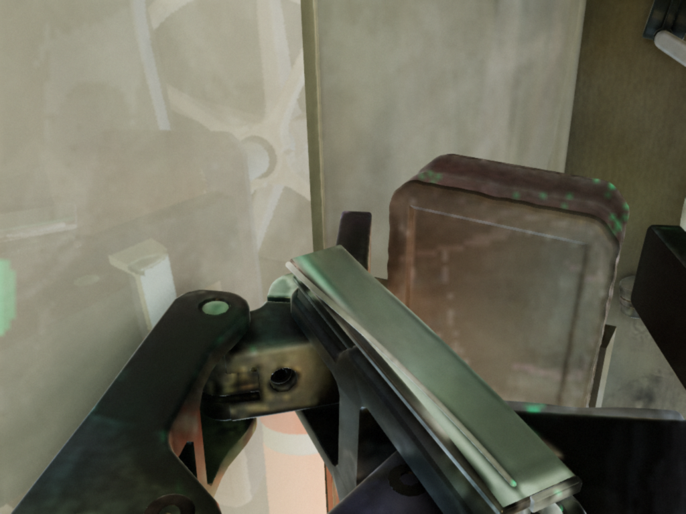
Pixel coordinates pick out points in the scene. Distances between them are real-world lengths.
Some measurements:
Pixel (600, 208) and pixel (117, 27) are 10 cm apart.
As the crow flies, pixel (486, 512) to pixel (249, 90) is 10 cm.
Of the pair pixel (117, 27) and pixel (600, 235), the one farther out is pixel (600, 235).
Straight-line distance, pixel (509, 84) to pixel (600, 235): 33 cm.
